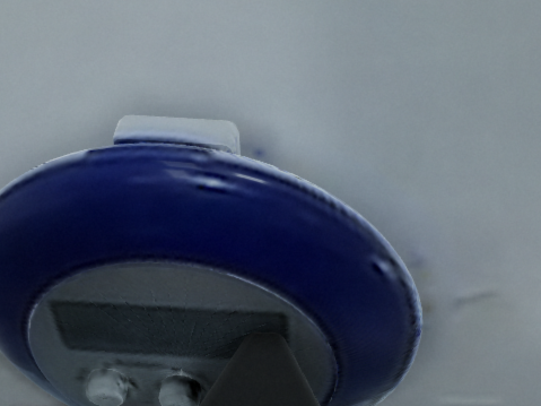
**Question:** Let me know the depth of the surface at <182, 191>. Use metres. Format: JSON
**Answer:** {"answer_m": 0.100}

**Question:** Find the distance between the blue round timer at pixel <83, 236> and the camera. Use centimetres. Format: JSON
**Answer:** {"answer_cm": 10.4}

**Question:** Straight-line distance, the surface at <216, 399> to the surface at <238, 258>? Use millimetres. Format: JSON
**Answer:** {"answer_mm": 22}

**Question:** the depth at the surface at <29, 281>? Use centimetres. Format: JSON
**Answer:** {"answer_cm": 11.0}

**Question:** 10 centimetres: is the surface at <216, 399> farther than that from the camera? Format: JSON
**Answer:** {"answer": false}

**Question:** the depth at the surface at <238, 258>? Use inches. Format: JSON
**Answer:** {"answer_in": 4.0}

